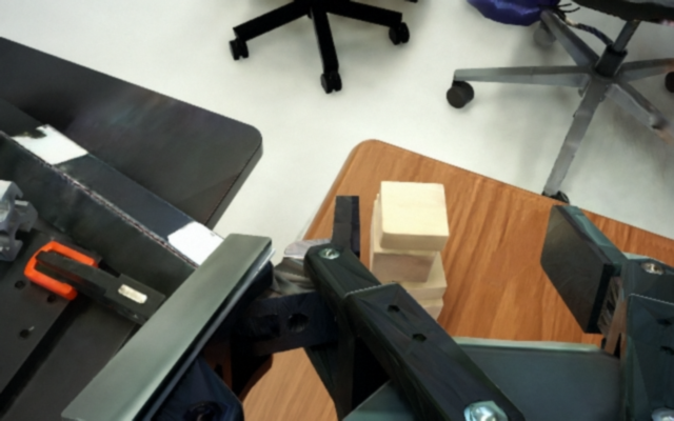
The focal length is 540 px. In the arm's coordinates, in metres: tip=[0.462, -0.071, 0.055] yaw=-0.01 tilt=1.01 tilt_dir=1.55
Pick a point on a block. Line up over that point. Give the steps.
Block: pixel (400, 209)
Spot straight below the gripper: (394, 366)
Error right in the picture ≈ -0.007 m
Error up in the picture ≈ 0.043 m
Picture right, in the arm's axes = (cos(yaw), sin(yaw)) = (cos(-0.01), sin(-0.01)) = (1.000, -0.010)
Picture up, in the arm's axes = (-sin(yaw), cos(yaw)) = (0.010, 1.000)
Move = error right × picture right + error up × picture up = -0.007 × (1.000, -0.010) + 0.043 × (0.010, 1.000) = (-0.007, 0.043) m
Target = tip + move = (0.462, -0.071) + (-0.007, 0.043) = (0.455, -0.028) m
Distance to move = √((-0.007)² + 0.043²) = 0.044 m
Lined up already (within 0.02 m)? 0.044 ≥ 0.02, so no
